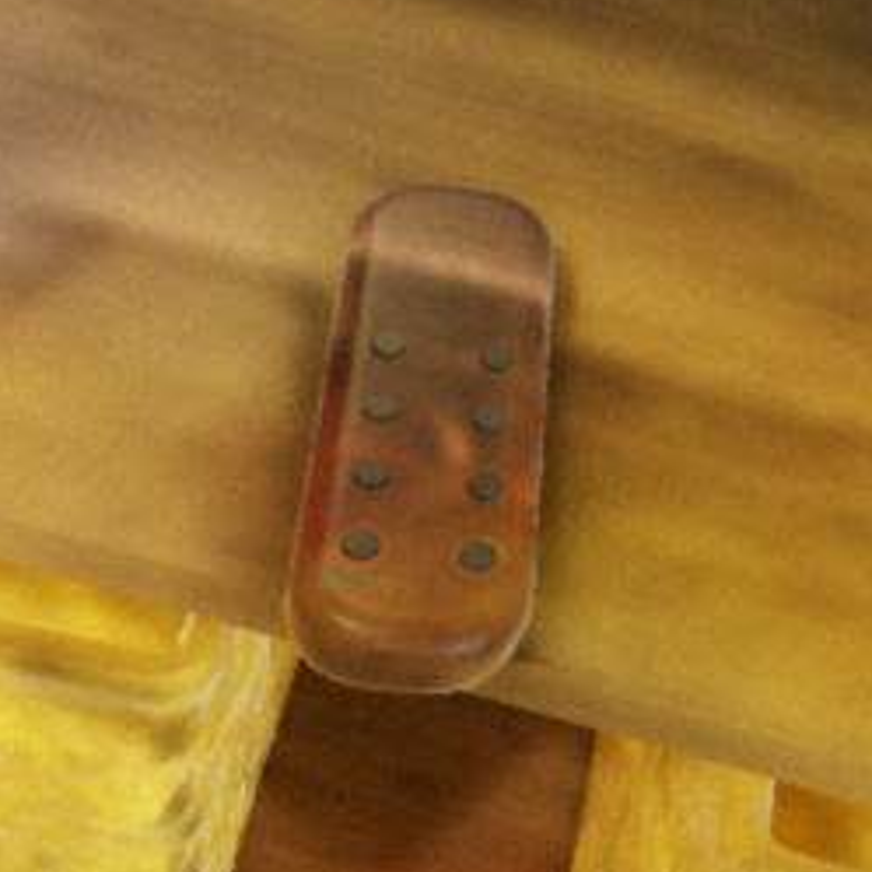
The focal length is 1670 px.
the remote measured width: 1.7 inches.
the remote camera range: 13.2 inches.
